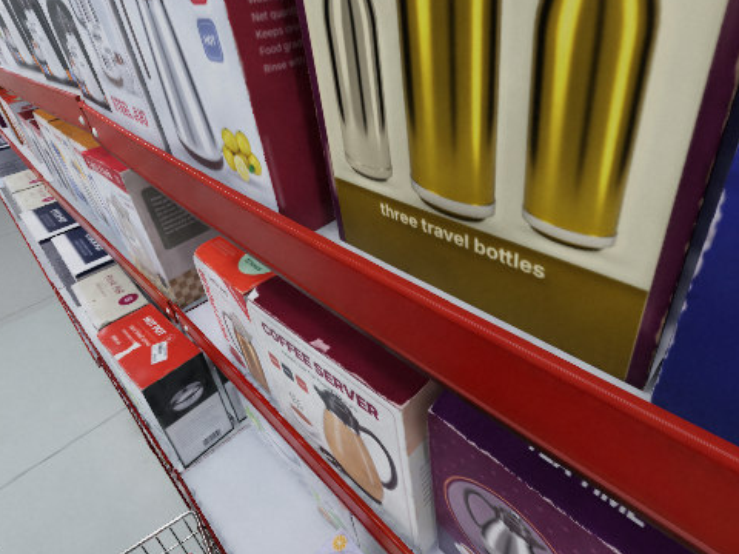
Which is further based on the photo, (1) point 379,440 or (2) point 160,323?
(2) point 160,323

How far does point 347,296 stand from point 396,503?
25.6 centimetres

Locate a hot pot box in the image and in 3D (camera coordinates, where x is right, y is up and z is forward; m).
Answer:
(142, 342), at (-0.409, -0.111, 0.862)

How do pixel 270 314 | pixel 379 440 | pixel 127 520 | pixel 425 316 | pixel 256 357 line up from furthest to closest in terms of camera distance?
pixel 127 520, pixel 256 357, pixel 270 314, pixel 379 440, pixel 425 316

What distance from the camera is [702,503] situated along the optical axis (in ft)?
0.435

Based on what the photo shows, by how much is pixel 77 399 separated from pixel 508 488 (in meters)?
2.329

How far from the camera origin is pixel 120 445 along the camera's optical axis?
75.34 inches

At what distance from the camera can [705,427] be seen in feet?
0.482

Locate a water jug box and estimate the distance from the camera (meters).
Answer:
(60, 128), 0.872 meters

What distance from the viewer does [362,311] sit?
0.746ft

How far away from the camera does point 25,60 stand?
2.221ft

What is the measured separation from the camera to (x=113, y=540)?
1629 mm

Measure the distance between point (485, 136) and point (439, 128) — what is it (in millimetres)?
21

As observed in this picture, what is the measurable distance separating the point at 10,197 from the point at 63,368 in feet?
2.899

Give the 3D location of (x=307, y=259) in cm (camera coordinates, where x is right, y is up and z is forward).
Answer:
(-3.3, 1.1, 24.4)

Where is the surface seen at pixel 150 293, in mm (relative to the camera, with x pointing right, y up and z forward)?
(-384, -21, 825)

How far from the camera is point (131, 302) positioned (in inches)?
37.95

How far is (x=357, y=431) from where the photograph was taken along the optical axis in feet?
1.275

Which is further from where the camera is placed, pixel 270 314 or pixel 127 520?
pixel 127 520
